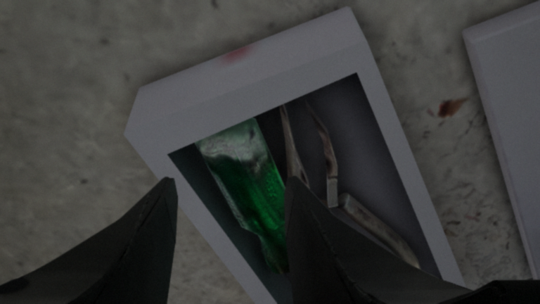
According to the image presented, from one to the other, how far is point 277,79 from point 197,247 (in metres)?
0.128

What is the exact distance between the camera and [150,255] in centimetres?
11.2

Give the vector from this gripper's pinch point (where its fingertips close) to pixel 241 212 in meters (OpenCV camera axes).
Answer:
(-0.001, 0.020, 0.076)

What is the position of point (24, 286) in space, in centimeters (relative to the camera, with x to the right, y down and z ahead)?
(-3.5, 1.9, 7.4)

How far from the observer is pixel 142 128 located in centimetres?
18.8

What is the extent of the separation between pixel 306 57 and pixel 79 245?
10.9 centimetres

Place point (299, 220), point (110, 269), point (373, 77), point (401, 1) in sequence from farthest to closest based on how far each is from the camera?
point (401, 1)
point (373, 77)
point (299, 220)
point (110, 269)

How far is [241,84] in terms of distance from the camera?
0.597 feet

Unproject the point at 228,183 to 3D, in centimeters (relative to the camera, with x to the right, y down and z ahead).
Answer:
(-1.7, 1.3, 20.9)

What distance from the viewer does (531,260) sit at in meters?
0.277

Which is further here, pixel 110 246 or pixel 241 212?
pixel 241 212

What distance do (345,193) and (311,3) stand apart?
92 mm

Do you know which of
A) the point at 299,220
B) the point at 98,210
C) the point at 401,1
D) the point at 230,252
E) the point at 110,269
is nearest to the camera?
the point at 110,269

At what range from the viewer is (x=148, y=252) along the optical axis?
0.110 m

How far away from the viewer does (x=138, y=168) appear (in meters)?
0.242

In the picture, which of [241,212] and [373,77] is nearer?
[373,77]

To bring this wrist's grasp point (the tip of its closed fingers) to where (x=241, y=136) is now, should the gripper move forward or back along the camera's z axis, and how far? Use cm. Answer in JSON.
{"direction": "forward", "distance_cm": 5.4}

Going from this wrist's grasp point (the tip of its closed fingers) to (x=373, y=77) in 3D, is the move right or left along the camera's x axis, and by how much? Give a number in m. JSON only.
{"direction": "right", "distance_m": 0.047}

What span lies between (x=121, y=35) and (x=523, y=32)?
156mm

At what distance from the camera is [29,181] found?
0.243m

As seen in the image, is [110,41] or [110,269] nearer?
[110,269]

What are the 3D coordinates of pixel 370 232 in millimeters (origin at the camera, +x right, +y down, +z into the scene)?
(49, 40, 253)

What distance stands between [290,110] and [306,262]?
0.373 ft

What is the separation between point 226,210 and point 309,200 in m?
0.114

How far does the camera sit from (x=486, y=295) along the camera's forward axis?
0.037m

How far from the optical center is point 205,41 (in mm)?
207

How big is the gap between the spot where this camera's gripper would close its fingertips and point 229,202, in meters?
0.077
